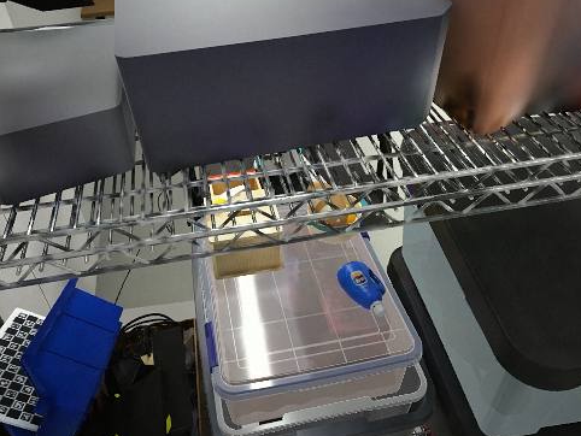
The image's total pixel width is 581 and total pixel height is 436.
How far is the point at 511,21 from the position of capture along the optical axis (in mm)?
465

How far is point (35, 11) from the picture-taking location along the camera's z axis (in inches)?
88.24

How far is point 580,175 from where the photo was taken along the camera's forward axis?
53.2 cm

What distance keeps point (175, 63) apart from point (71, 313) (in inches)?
28.77

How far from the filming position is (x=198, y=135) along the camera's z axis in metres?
0.498

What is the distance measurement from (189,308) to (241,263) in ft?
4.489

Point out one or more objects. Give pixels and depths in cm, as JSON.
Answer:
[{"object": "blue bin", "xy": [69, 375], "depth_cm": 87.4}]

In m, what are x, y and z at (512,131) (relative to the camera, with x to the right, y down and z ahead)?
(0.442, -0.171, 1.035)

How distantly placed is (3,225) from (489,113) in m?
1.414

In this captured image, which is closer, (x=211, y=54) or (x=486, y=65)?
(x=211, y=54)

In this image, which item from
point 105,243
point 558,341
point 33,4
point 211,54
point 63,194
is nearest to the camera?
point 211,54

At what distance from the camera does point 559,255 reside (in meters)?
0.781

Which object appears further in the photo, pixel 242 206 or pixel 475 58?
pixel 475 58

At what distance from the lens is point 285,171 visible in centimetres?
51.1

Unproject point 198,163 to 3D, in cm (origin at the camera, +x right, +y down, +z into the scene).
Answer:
(-9.2, -5.5, 51.8)

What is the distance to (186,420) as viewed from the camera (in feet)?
3.139

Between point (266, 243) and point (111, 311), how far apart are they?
702 millimetres

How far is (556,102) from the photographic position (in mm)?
571
